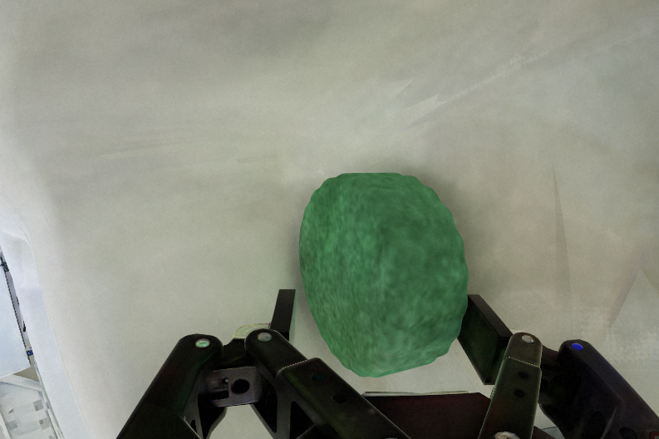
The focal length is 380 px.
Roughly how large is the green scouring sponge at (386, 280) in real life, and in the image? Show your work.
Physical span ≈ 8.6 cm
Opposite edges: (363, 173), (406, 369)
Span in pixels = √((406 - 363)² + (369 - 173)²) = 201 px
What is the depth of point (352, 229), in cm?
16.2
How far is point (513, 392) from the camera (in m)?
0.080
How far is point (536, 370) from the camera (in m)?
0.087
